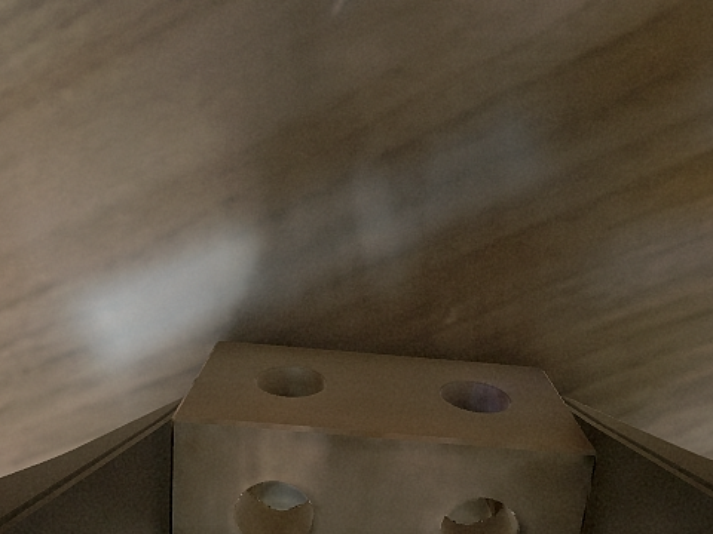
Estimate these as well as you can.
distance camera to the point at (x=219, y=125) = 11.0 centimeters
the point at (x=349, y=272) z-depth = 11.7 centimeters
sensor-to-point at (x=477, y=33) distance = 10.6 centimeters
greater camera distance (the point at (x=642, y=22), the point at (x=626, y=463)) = the point at (x=642, y=22)
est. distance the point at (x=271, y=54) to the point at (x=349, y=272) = 4.0 centimeters
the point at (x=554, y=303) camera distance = 11.7 centimeters
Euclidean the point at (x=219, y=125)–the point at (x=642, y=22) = 7.2 centimeters
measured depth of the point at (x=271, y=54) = 10.7 centimeters
